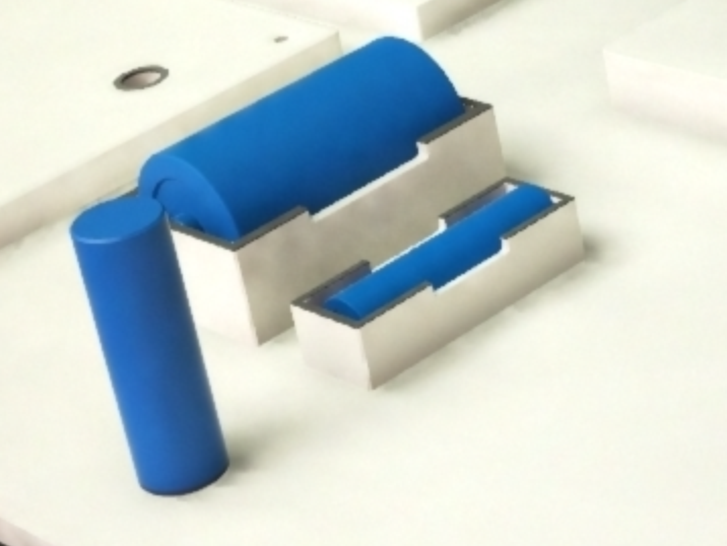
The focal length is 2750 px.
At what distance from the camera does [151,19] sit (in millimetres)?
640

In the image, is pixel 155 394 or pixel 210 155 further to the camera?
pixel 210 155

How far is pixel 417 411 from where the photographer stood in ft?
1.554

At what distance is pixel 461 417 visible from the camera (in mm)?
469

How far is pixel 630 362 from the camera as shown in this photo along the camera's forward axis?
18.66 inches

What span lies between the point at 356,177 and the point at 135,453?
0.082m

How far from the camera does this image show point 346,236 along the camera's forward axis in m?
0.514

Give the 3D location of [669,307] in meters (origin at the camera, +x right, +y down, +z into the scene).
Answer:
(0.054, 0.006, 0.489)

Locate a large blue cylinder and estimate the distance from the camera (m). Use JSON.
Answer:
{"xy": [287, 159], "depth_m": 0.511}

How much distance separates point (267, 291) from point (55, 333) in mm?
47

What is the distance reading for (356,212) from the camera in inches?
20.23

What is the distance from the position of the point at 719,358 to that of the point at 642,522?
0.050 m

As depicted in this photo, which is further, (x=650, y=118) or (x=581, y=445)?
(x=650, y=118)

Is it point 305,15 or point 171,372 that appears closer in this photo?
point 171,372

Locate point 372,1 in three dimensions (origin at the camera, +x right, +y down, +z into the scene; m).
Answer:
(0.002, -0.062, 0.627)

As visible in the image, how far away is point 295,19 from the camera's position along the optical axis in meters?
0.623

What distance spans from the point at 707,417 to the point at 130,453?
9.7 centimetres

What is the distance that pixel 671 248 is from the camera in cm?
50.8
